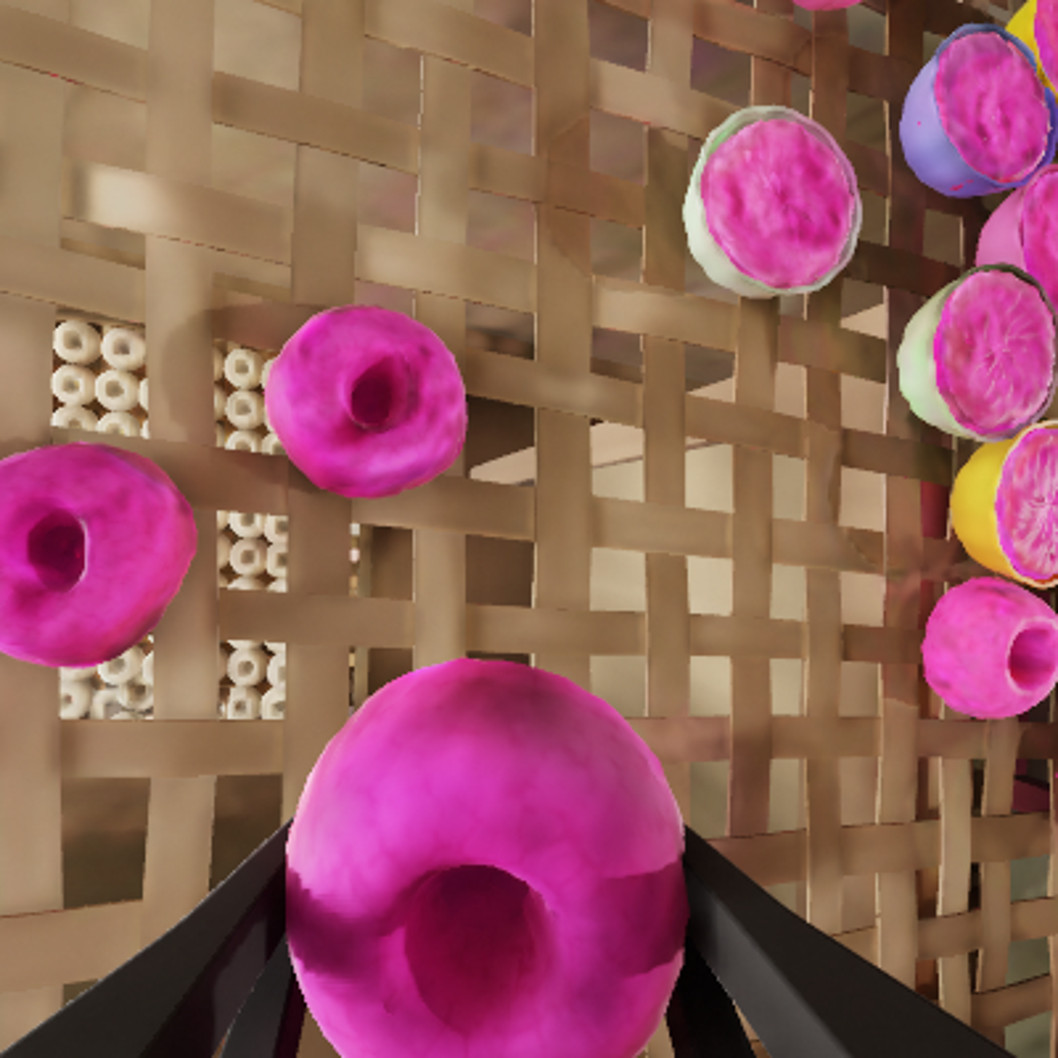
For the filled pale mint mould @ (x=707, y=247), is its width over 5.6 inches?
no
The pink ring @ (x=30, y=538) — depth? A rough figure will do.
Estimated at 6 inches.
What is the depth value of the pink filling @ (x=985, y=318)? A rough figure will do.
Depth: 9 inches.
Distance of the pink ring @ (x=30, y=538) relative to the pink filling @ (x=985, y=318)? A rough figure will do.
Straight line: 13 inches.
